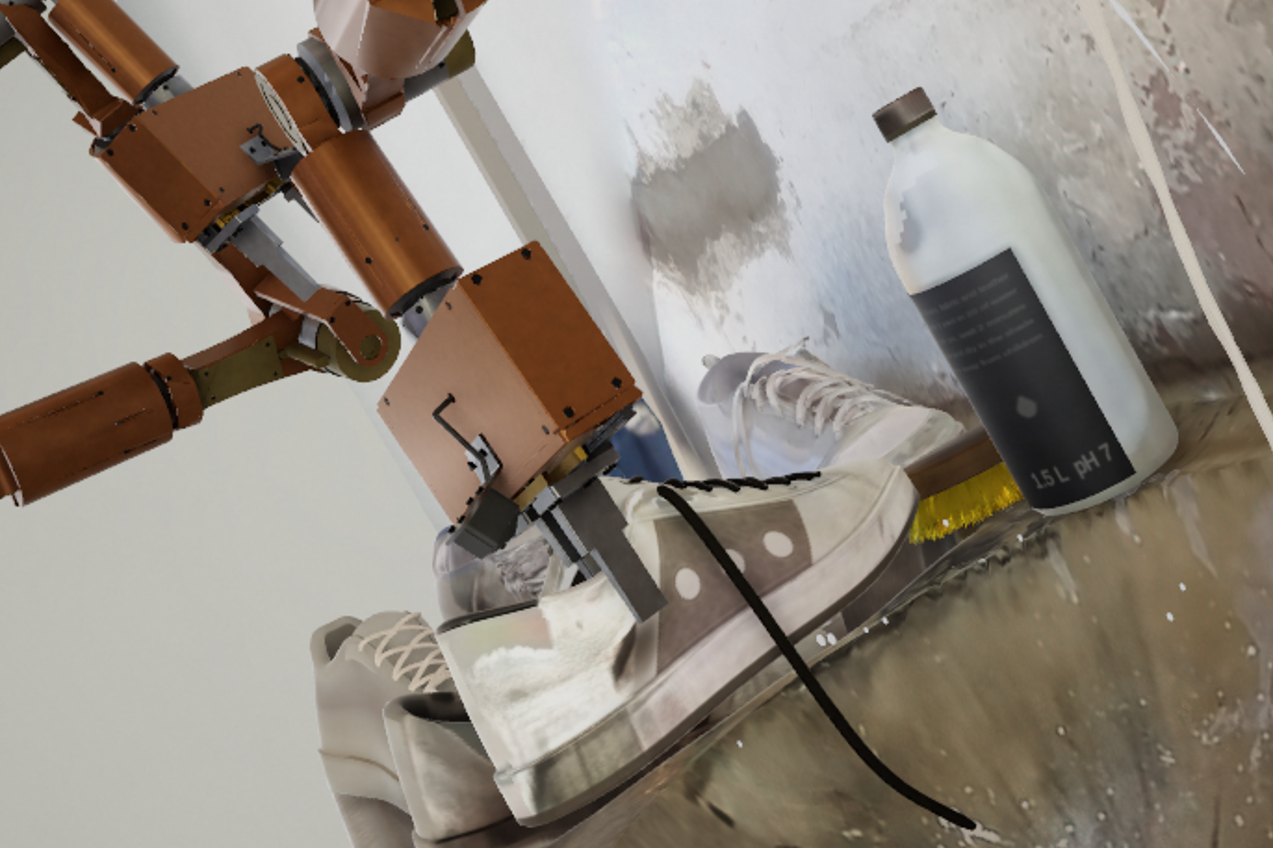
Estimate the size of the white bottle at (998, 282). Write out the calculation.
True span ≈ 23.0 cm
Edges: (909, 122), (1117, 495)
Span in pixels = sqrt((1117 - 909)^2 + (495 - 122)^2) = 427 px
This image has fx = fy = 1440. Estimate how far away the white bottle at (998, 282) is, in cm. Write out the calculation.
Depth = focal length * true span / span in pixels = 1440 * 23.0 / 427 = 77.6 cm
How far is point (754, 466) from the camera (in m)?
1.086
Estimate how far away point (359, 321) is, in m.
1.117
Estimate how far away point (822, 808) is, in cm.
75.2
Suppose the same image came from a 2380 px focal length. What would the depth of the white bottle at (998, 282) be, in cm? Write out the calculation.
Depth = focal length * true span / span in pixels = 2380 * 23.0 / 427 = 128.2 cm
